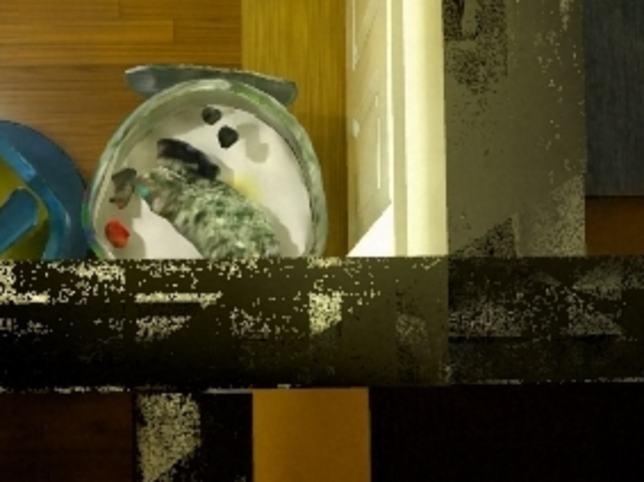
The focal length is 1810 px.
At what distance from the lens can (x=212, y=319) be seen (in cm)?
141.9

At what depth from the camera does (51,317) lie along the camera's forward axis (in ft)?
4.637

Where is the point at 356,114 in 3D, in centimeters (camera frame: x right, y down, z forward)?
(6.8, -25.3, 362.1)

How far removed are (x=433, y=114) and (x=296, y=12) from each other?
2431 mm

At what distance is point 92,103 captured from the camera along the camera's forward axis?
3.878 metres

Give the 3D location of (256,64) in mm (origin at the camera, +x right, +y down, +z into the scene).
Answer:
(-143, -382, 3901)

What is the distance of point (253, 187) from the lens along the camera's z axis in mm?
3541

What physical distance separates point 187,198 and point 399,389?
2.364ft

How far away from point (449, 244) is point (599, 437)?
2.524m

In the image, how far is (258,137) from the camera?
3.576 meters

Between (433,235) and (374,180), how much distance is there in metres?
1.635

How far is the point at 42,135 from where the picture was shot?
3.849 metres

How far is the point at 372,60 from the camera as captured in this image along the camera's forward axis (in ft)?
10.492

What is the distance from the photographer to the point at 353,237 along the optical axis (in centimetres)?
369.3

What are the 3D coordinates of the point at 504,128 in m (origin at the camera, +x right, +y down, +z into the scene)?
(0.145, -0.090, 1.441)

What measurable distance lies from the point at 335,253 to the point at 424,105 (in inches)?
90.17

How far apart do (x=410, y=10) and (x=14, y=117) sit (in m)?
2.288

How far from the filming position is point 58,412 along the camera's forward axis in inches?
150.54
